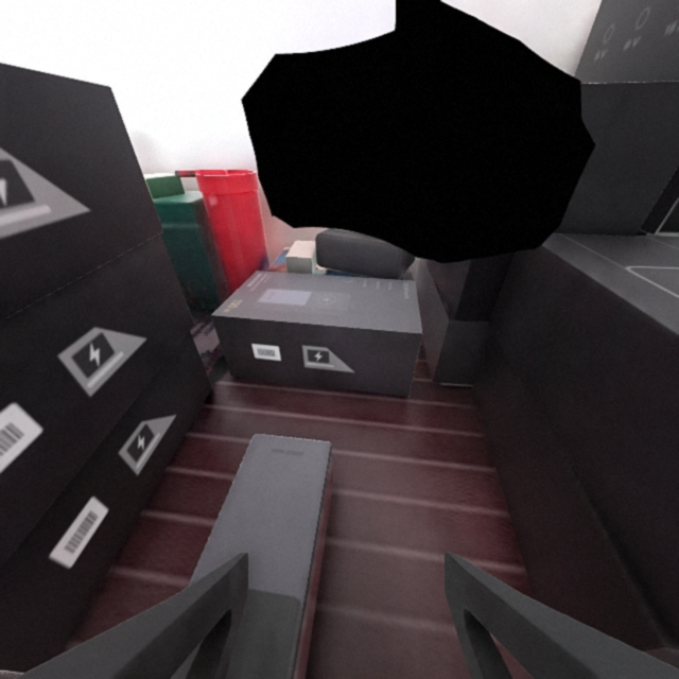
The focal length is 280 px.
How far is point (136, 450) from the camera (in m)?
0.18
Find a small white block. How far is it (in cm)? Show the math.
Pixel: (305, 254)
Edges: (285, 257), (315, 257)
Apparent size = 315 - 285 = 30 px
Real size ≈ 3.5 cm
Distance from the camera = focal length · real size / apparent size = 280 · 3.5 / 30 = 32.7 cm
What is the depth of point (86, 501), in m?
0.14
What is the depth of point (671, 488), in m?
0.09
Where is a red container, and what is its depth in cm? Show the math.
Pixel: (237, 211)
Edges: (215, 244), (264, 231)
Apparent size = √((264 - 215)² + (244 - 231)²) = 51 px
Real size ≈ 6.2 cm
Distance from the camera = focal length · real size / apparent size = 280 · 6.2 / 51 = 34.0 cm
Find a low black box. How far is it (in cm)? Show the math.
Pixel: (296, 325)
Edges: (211, 315), (421, 339)
Apparent size = √((421 - 211)² + (339 - 315)²) = 211 px
Real size ≈ 18.2 cm
Distance from the camera = focal length · real size / apparent size = 280 · 18.2 / 211 = 24.2 cm
